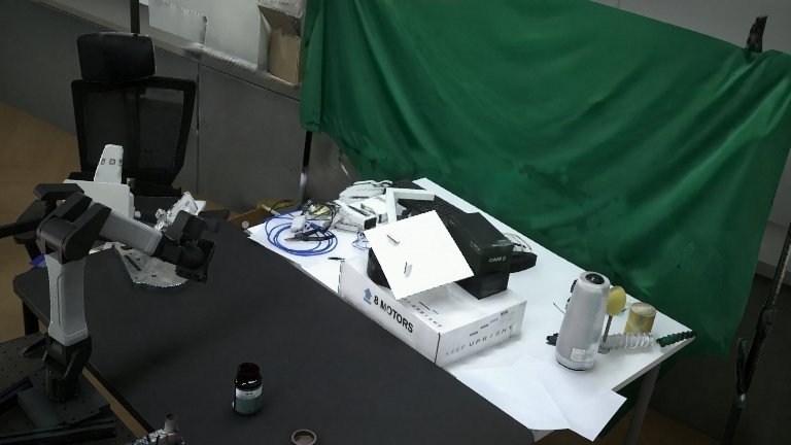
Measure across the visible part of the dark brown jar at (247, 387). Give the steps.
Physical size ≈ 12.3 cm
Edges: (245, 416), (249, 362)
Apparent size = √((249 - 245)² + (416 - 362)²) = 54 px
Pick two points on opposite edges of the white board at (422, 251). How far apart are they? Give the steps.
Physical size ≈ 21.4 cm
Edges: (381, 265), (454, 242)
Apparent size = √((454 - 381)² + (265 - 242)²) = 77 px
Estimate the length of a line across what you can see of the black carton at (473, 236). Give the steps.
Physical size ≈ 22.3 cm
Edges: (452, 215), (506, 269)
Apparent size = √((506 - 452)² + (269 - 215)²) = 76 px
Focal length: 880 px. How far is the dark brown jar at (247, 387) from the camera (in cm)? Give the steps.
Depth = focal length × physical size / apparent size = 880 × 12.3 / 54 = 200.4 cm
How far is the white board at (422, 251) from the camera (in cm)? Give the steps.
Depth = focal length × physical size / apparent size = 880 × 21.4 / 77 = 244.6 cm
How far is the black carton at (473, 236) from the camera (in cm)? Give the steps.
Depth = focal length × physical size / apparent size = 880 × 22.3 / 76 = 258.2 cm
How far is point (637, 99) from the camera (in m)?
2.635
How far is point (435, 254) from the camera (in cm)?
238.9
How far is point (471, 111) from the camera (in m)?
3.123
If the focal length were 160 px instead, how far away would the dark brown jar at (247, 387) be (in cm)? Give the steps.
Depth = focal length × physical size / apparent size = 160 × 12.3 / 54 = 36.4 cm
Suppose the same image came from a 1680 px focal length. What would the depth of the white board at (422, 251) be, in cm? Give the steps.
Depth = focal length × physical size / apparent size = 1680 × 21.4 / 77 = 466.9 cm
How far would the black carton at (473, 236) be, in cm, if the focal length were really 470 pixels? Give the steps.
Depth = focal length × physical size / apparent size = 470 × 22.3 / 76 = 137.9 cm
